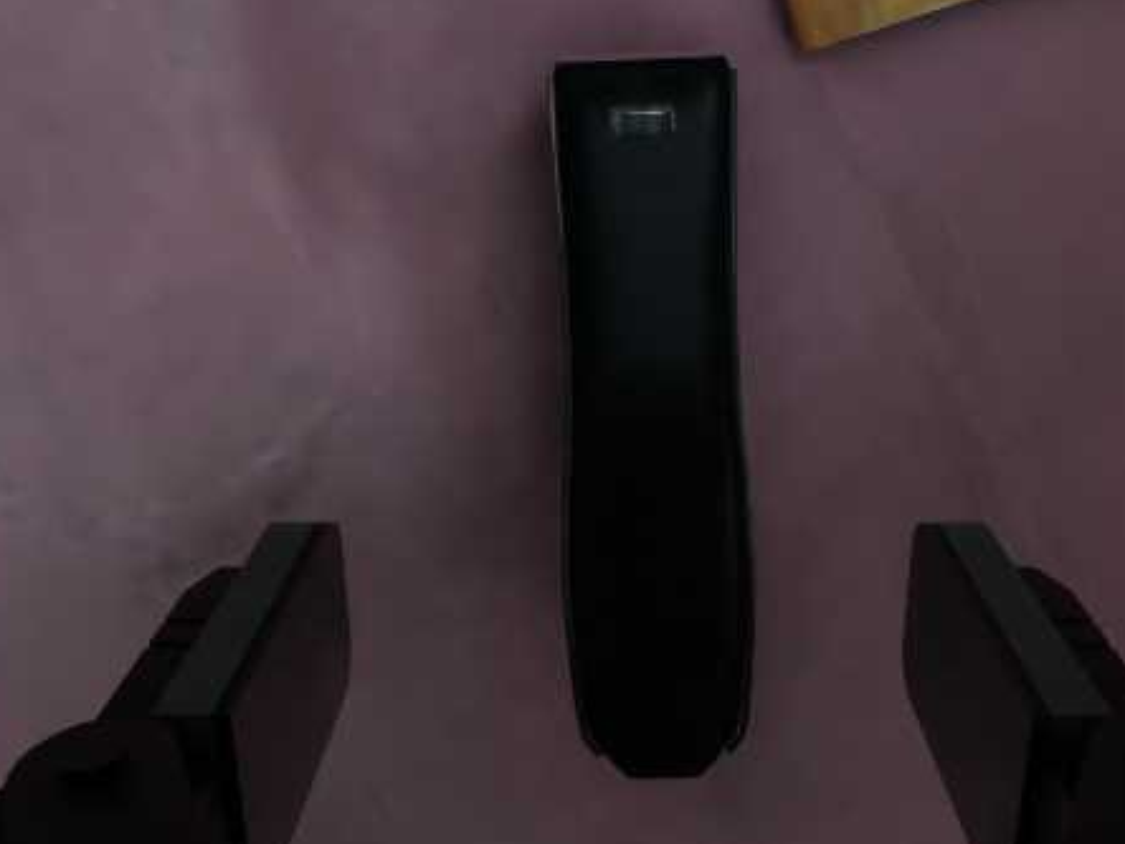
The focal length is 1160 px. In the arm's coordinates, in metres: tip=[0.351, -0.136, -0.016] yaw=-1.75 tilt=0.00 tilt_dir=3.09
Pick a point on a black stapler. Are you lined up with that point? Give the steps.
Black stapler: pixel (644, 404)
Where the gripper would land: (624, 419)
Offset right in the picture ≈ 0.003 m
Offset up in the picture ≈ 0.003 m
Picture right, in the arm's axes = (cos(yaw), sin(yaw)) = (cos(-1.75), sin(-1.75)) = (-0.178, -0.984)
Picture up, in the arm's axes = (-sin(yaw), cos(yaw)) = (0.984, -0.178)
Move = offset right * picture right + offset up * picture up = 0.003 * (-0.178, -0.984) + 0.003 * (0.984, -0.178) = (0.002, -0.003) m
New position = tip + move = (0.351, -0.136) + (0.002, -0.003) = (0.353, -0.139) m
Length of the move = sqrt(0.002^2 + (-0.003)^2) = 0.004 m
Lined up (within 0.02 m)? 0.004 < 0.02, so yes
